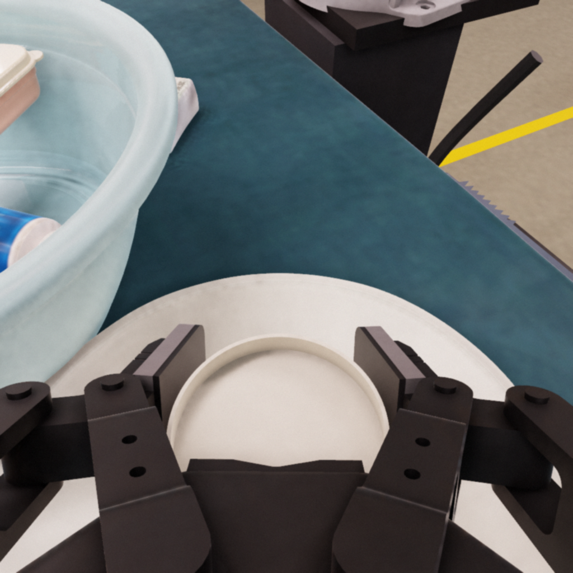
Say the depth of the spot at [18, 536].
Answer:
around 9.8 centimeters
How much farther from the viewer is the spot at [323, 379] than the spot at [16, 435]?
Answer:
around 3.6 centimeters
Of the spot at [40, 261] and the spot at [398, 452], which lies nearer to the camera?
Answer:
the spot at [398, 452]
Is the spot at [122, 432] nearer than 4.2 centimeters to the camera or not? (Y/N)
Answer:
N
How far back from the lens is the spot at [417, 410]?
Answer:
around 10.1 centimeters
The spot at [122, 432] to the spot at [323, 379], how far?
Answer:
around 6.1 centimeters
